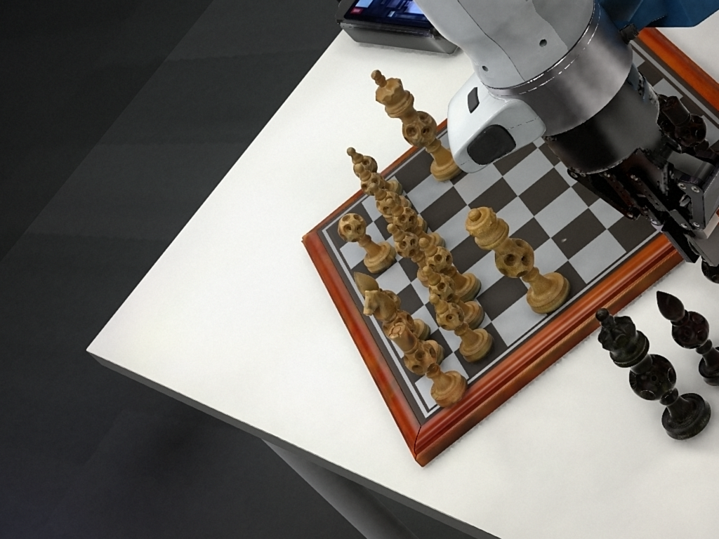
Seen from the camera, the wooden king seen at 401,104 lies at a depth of 5.1 feet.
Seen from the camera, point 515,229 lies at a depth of 4.9 feet.
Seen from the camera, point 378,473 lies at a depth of 4.7 feet.
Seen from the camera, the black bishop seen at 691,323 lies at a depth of 4.1 feet.
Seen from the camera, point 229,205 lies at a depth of 6.1 feet.
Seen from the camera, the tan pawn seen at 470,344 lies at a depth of 4.6 feet.
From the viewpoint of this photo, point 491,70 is 3.7 feet away.
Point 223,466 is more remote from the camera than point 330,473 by 3.1 feet.
